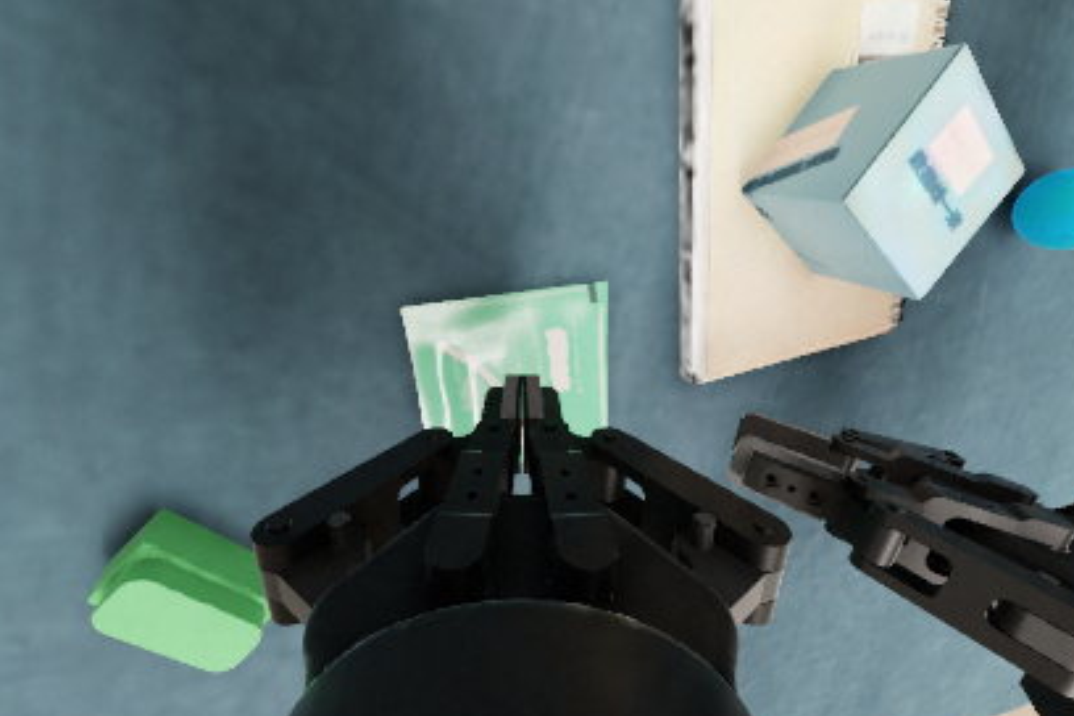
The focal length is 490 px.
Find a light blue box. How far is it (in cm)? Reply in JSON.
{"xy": [875, 146], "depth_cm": 18.9}
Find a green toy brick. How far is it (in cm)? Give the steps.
Location: (172, 583)
Edges: (110, 560), (262, 629)
Apparent size = sqrt((262 - 110)^2 + (629 - 560)^2) = 167 px
Physical size: about 6.9 cm
Distance from the camera = focal length * physical size / apparent size = 490 * 6.9 / 167 = 20.2 cm
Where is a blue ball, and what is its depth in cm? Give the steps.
Location: (1070, 222)
Edges: (1071, 169), (1071, 249)
Apparent size = 249 - 169 = 80 px
Physical size: about 4.8 cm
Distance from the camera = focal length * physical size / apparent size = 490 * 4.8 / 80 = 29.4 cm
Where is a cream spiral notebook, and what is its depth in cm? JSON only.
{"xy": [756, 290], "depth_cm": 26.6}
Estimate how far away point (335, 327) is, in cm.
21.1
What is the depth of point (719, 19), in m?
0.213
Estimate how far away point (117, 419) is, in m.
0.195
